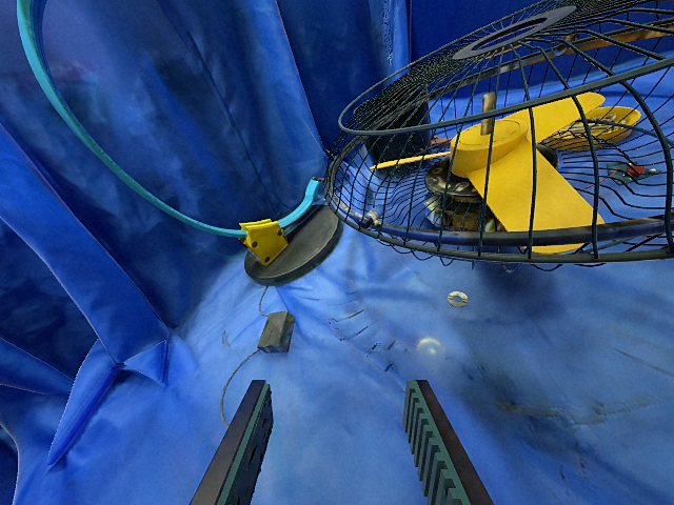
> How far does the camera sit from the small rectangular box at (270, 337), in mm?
Approx. 202 mm.
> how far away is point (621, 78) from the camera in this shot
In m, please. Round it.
Approx. 0.06 m.
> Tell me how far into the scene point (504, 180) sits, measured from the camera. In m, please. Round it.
Approx. 0.15 m.
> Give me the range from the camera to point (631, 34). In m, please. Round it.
Approx. 0.16 m.
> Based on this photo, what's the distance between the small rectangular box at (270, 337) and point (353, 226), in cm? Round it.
Approx. 15 cm.
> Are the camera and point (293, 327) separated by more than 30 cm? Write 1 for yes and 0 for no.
0
